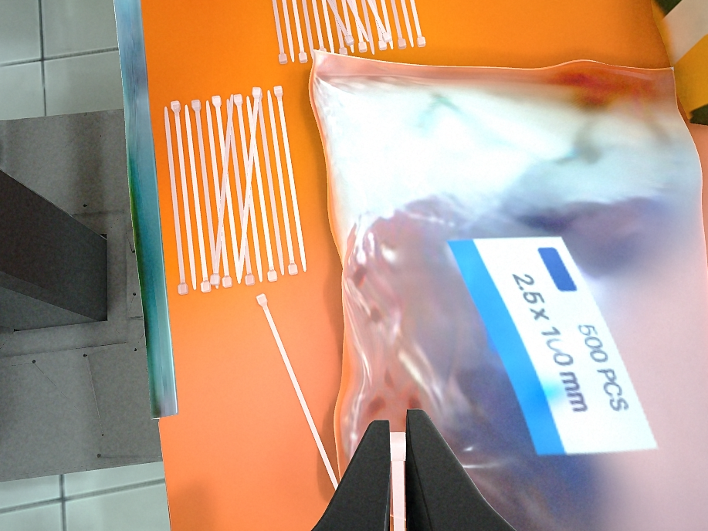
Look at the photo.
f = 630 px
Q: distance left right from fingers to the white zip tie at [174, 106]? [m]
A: Left 0.107 meters.
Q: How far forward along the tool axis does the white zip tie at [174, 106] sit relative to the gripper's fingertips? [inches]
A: 9.2 inches.
